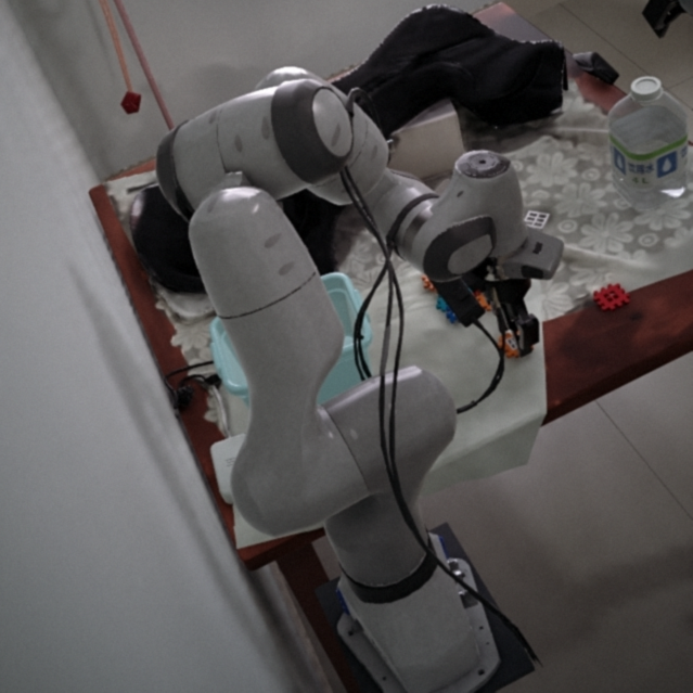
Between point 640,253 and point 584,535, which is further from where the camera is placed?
point 584,535

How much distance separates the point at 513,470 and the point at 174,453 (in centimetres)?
129.7

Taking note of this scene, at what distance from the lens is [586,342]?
1.63 metres

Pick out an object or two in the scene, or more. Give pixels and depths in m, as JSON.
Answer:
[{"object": "red block", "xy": [604, 302], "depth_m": 1.663}, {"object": "clear plastic water bottle", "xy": [636, 161], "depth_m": 1.698}, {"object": "black cable", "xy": [189, 390], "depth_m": 1.722}, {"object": "black jacket", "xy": [439, 62], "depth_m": 1.912}]

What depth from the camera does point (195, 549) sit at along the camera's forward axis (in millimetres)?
1093

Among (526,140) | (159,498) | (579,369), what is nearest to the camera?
(159,498)

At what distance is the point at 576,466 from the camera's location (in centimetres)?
247.1

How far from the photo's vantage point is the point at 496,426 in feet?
5.13

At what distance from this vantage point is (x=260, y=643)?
1.30 m

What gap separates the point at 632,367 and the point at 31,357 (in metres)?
1.08

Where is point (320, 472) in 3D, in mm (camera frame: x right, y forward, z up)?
(-26, 1092, -127)

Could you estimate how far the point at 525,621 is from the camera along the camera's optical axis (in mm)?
2252

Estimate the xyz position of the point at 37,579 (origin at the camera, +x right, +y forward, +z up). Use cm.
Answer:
(-12.9, 45.2, -9.7)

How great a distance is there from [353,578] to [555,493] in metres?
1.25

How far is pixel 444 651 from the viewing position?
126.7cm

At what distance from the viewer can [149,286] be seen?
1.95 metres

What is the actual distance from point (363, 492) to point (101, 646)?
63.2 centimetres

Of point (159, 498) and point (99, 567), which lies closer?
point (99, 567)
